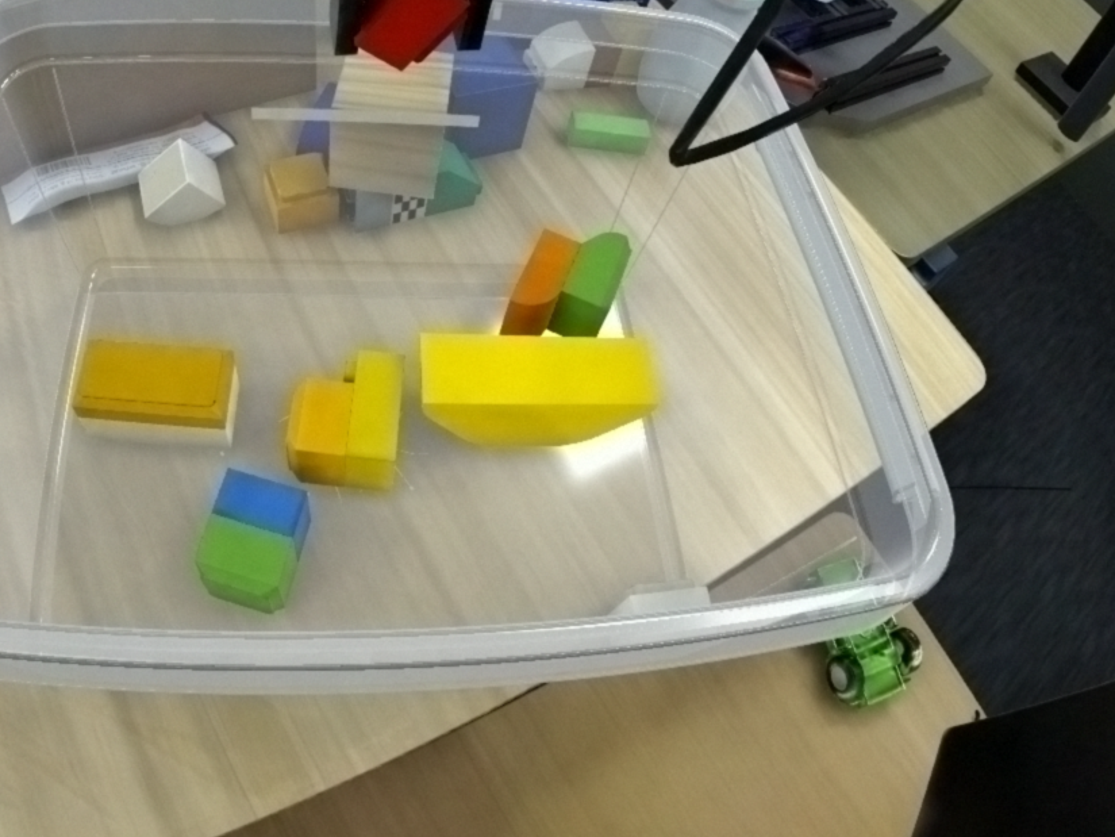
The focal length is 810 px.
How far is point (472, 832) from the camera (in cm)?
36.2
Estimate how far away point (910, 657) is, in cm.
44.0
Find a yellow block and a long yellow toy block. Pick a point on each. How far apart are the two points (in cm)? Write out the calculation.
Yellow block: pixel (366, 419), depth ≈ 30.4 cm
Long yellow toy block: pixel (557, 377), depth ≈ 32.1 cm
Gap across the image ≈ 7.5 cm
Depth gap = 32.1 - 30.4 = 1.7 cm
Distance = √(gap across the image² + depth gap²) = √(7.5² + 1.7²) = 7.7 cm
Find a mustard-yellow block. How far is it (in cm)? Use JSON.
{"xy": [120, 410], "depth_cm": 28.2}
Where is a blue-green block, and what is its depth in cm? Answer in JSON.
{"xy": [242, 533], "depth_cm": 26.6}
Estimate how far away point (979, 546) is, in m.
1.385
